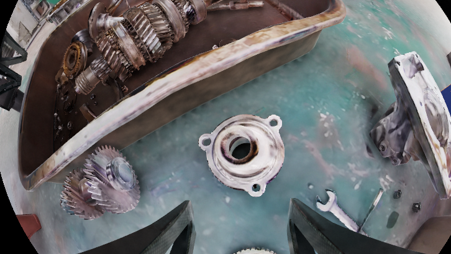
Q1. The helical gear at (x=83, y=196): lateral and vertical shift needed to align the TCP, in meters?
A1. That's 0.198m to the left and 0.062m down.

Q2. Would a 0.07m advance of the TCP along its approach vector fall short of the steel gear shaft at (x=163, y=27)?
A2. Yes.

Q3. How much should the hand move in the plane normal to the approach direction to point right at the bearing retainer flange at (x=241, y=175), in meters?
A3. It's 0.002m to the right and 0.020m down in the gripper's frame.

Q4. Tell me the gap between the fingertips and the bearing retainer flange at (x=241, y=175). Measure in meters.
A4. 0.068m, roughly.

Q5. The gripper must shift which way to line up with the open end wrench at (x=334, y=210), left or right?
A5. Right, no doubt.

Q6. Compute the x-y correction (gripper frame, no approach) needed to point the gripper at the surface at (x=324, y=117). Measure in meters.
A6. The sideways and vertical offset from the gripper's axis to the surface at (x=324, y=117) is 0.129m to the right and 0.011m up.

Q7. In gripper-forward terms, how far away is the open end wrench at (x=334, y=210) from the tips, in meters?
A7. 0.069m along the approach axis.

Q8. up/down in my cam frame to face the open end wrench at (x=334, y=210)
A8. Direction: down.

